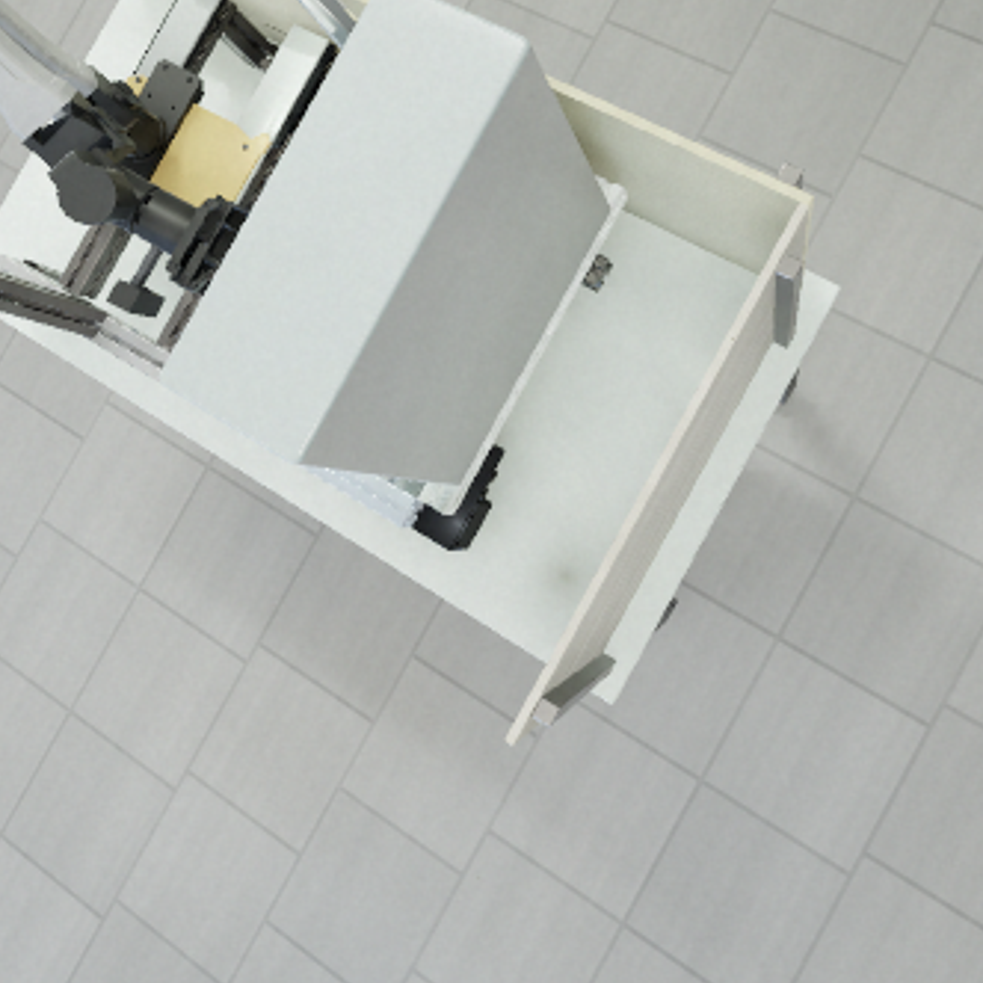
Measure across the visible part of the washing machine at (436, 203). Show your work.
Physical size ≈ 37.3 cm
Opposite edges: (290, 464), (527, 41)
Size in the image = √((527 - 290)² + (464 - 41)²) = 485 px
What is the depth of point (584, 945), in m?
1.965
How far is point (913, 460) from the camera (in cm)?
196.9
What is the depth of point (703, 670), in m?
1.994
